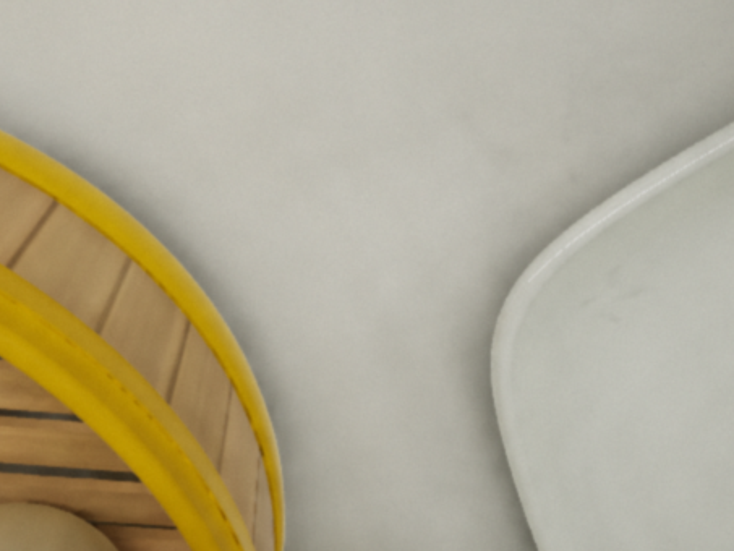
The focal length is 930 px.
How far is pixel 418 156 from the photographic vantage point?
21.2 centimetres

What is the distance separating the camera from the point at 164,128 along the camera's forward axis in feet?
0.675

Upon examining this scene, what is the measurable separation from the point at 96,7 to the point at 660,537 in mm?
193

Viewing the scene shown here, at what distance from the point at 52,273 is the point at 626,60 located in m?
0.129

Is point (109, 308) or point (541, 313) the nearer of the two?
point (109, 308)

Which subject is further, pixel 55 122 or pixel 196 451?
pixel 55 122

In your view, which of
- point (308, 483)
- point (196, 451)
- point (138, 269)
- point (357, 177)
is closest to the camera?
point (196, 451)

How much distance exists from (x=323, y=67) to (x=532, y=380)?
84 millimetres

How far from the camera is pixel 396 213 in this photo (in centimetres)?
21.7

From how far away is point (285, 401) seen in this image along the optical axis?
236 millimetres

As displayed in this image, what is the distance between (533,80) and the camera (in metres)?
0.207

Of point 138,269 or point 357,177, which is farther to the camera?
point 357,177

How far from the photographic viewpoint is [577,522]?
239 millimetres

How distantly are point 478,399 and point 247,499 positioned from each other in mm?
78

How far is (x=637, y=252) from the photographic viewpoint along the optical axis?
0.208 m

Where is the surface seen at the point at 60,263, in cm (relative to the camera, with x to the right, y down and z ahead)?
(-5.5, -0.2, 16.5)

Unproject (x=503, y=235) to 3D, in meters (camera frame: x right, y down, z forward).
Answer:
(0.032, -0.009, 0.221)

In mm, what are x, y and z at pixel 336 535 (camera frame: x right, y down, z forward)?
(-8, 72, 254)

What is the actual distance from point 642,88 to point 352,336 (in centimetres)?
8.8

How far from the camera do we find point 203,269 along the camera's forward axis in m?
0.220

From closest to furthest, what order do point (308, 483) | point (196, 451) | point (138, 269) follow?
point (196, 451), point (138, 269), point (308, 483)

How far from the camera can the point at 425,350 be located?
0.233 m

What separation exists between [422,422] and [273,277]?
0.056m
